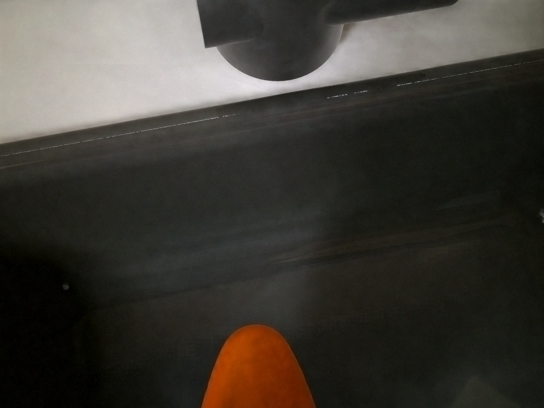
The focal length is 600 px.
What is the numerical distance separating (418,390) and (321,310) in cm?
4.2

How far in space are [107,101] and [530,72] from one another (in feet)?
0.367

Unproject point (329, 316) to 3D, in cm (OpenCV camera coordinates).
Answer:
(2.0, 3.9, 20.7)

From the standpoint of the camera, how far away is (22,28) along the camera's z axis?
16.5 centimetres

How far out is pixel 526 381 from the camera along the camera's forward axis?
0.666ft

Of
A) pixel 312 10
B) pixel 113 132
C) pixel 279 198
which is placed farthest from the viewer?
pixel 279 198

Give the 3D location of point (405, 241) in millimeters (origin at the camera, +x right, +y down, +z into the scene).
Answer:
(47, 13, 213)

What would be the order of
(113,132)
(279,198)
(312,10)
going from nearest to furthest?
(312,10), (113,132), (279,198)

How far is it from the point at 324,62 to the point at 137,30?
0.171 ft

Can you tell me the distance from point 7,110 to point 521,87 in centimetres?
13.6

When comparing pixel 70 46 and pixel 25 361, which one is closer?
pixel 70 46

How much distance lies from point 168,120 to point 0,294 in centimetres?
8.2

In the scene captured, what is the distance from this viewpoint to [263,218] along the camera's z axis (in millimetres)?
201

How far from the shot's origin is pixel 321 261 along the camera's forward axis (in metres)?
0.211

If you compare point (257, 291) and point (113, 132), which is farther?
point (257, 291)

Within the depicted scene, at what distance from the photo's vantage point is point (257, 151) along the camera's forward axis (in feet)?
0.534

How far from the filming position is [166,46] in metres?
0.164

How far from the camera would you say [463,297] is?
8.24 inches

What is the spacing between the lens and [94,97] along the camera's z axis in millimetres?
160

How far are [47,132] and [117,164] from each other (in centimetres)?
2.1

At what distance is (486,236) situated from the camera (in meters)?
0.214

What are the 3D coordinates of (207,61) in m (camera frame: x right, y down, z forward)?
(-0.017, -0.038, 0.163)
